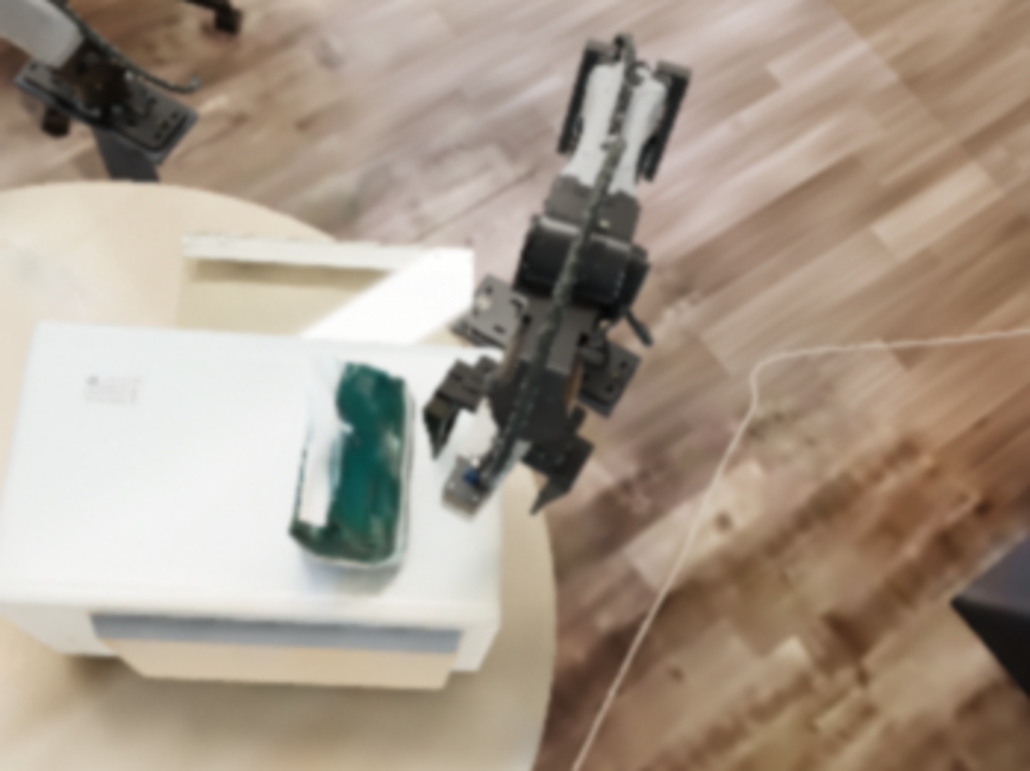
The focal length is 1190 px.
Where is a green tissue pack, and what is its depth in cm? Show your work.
Pixel: (363, 434)
Opposite edges: (347, 564), (365, 362)
Size in pixels = sqrt((365 - 347)^2 + (564 - 362)^2) = 203 px
Real size ≈ 16.9 cm
Depth = focal length * real size / size in pixels = 1190 * 16.9 / 203 = 99.1 cm
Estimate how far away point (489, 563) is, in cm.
101.5
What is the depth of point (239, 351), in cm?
106.5
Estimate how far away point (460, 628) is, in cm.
101.3
